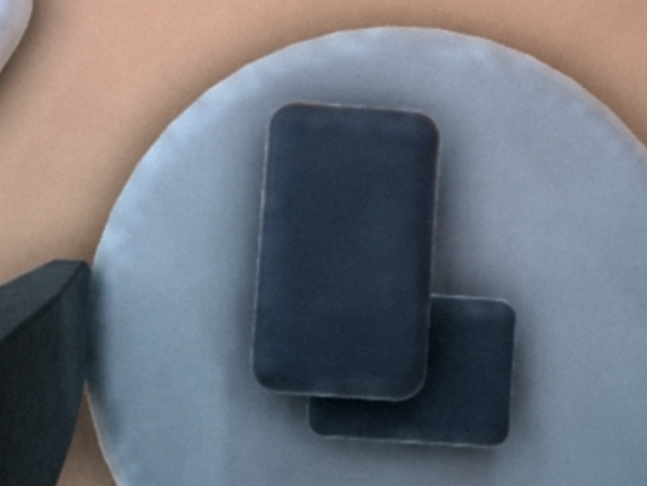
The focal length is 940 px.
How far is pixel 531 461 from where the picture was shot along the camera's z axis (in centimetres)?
10.5

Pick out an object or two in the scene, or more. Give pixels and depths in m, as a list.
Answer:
- dark navy rectangular block (350, 306): 0.094 m

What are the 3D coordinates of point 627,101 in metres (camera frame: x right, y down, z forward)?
(0.039, -0.018, 0.119)

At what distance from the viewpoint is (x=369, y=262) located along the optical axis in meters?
0.094

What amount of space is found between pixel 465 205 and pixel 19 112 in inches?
2.24

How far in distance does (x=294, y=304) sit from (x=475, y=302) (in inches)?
0.80

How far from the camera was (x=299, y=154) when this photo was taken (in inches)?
3.72

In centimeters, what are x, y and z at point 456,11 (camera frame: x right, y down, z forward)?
(1.7, -2.9, 11.9)

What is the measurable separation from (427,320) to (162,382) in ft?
0.103

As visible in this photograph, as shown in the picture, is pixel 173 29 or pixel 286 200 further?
pixel 173 29

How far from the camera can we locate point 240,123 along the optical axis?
0.107 meters

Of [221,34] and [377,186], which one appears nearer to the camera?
[377,186]

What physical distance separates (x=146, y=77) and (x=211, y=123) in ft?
0.057

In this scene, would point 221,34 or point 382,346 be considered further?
point 221,34

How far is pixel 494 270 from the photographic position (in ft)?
0.348

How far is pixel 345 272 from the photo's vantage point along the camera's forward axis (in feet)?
0.308

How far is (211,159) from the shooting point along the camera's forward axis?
10.7 centimetres

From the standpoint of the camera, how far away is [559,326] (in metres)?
0.106
